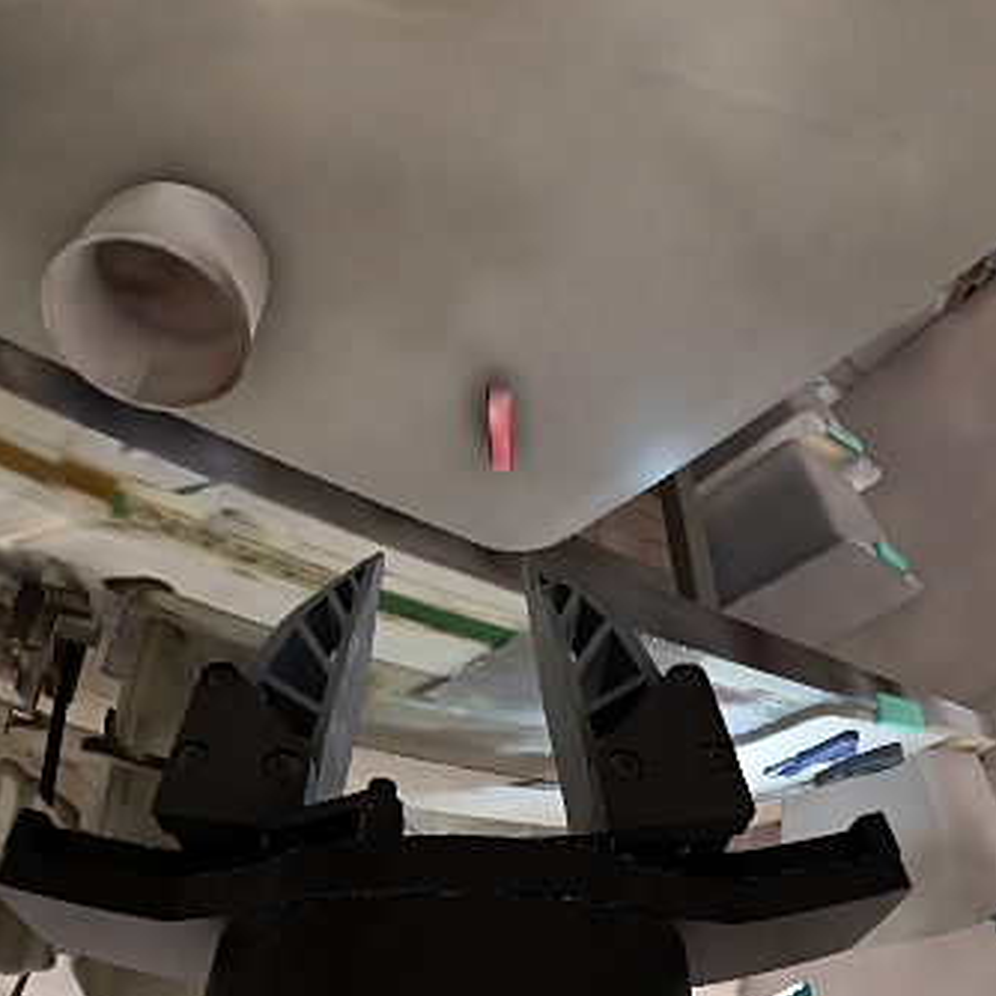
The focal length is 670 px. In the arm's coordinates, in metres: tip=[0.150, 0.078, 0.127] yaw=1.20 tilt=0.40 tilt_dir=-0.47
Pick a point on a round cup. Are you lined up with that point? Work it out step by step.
Round cup: at (114, 314)
Spot straight below the gripper: (460, 373)
Gap right in the image ≈ -0.108 m
Gap up in the image ≈ 0.029 m
Image right, in the arm's axes = (cos(yaw), sin(yaw)) = (cos(1.20), sin(1.20)) = (0.362, 0.932)
Image up, in the arm's axes = (-sin(yaw), cos(yaw)) = (-0.932, 0.362)
Move = gap right × image right + gap up × image up = -0.108 × (0.362, 0.932) + 0.029 × (-0.932, 0.362) = (-0.066, -0.090) m
Target = tip + move = (0.150, 0.078) + (-0.066, -0.090) = (0.084, -0.012) m
Distance to move = √((-0.066)² + (-0.090)²) = 0.112 m
Lined up (within 0.02 m)? 0.112 ≥ 0.02, so no
